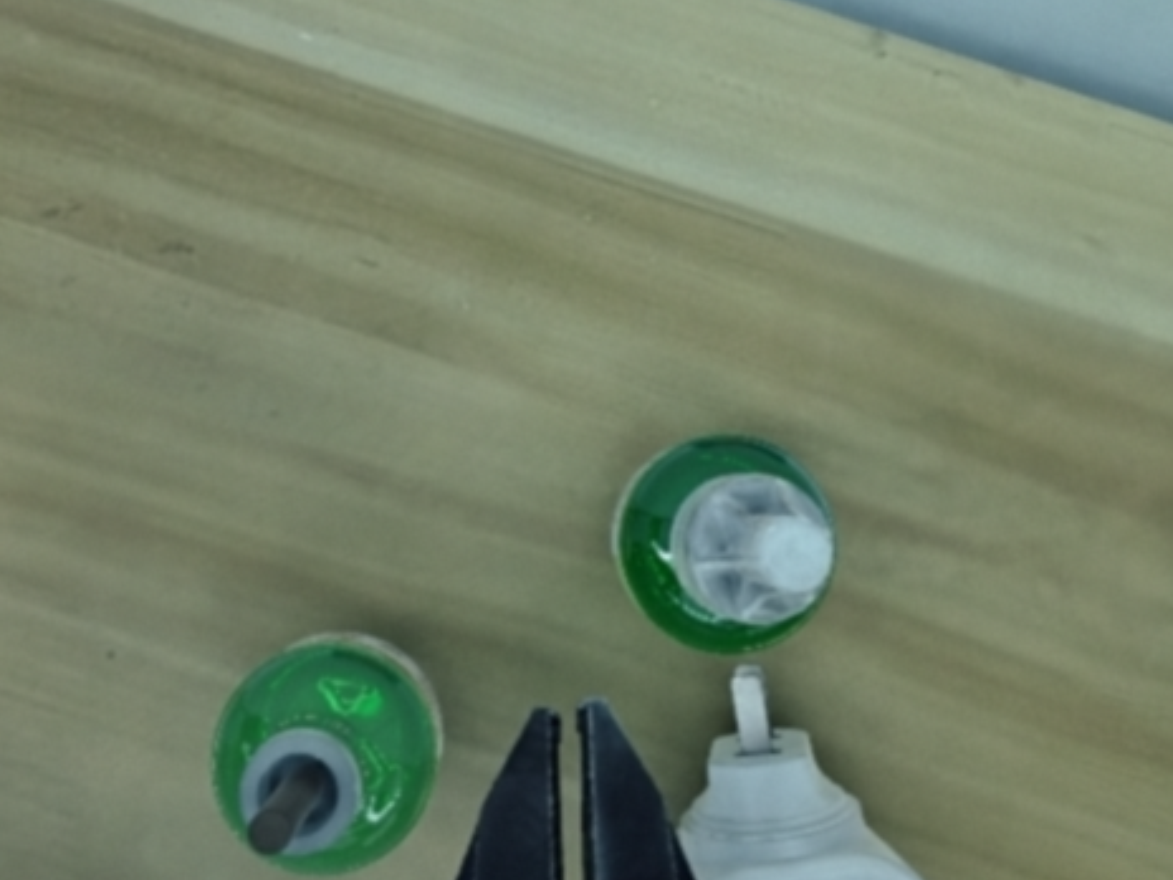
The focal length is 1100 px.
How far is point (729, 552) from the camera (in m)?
0.196
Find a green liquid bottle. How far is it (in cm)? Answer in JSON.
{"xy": [291, 790], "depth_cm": 18.5}
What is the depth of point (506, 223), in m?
0.262
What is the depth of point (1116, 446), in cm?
25.9
